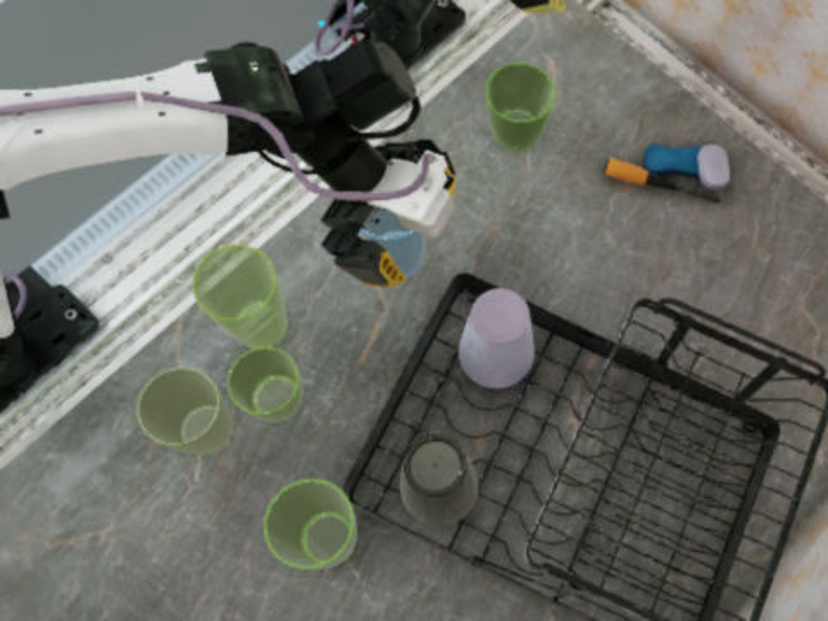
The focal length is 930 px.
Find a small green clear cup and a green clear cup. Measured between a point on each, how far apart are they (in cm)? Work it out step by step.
Small green clear cup: pixel (276, 385), depth ≈ 106.0 cm
Green clear cup: pixel (304, 526), depth ≈ 100.7 cm
Gap across the image ≈ 15.6 cm
Depth gap = 106.0 - 100.7 = 5.3 cm
Distance = √(gap across the image² + depth gap²) = √(15.6² + 5.3²) = 16.5 cm
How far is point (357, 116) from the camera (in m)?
0.82
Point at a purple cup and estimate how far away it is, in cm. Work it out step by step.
Pixel: (497, 326)
Edge pixels: (461, 338), (533, 338)
Apparent size = 533 - 461 = 72 px
Physical size ≈ 8.1 cm
Distance = focal length · physical size / apparent size = 930 · 8.1 / 72 = 104.6 cm
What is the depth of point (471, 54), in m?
1.26
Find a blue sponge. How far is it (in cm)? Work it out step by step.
Pixel: (673, 163)
Edge pixels: (643, 159), (698, 162)
Apparent size = √((698 - 643)² + (162 - 159)²) = 55 px
Physical size ≈ 7.1 cm
Distance = focal length · physical size / apparent size = 930 · 7.1 / 55 = 120.1 cm
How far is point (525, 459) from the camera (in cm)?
106.3
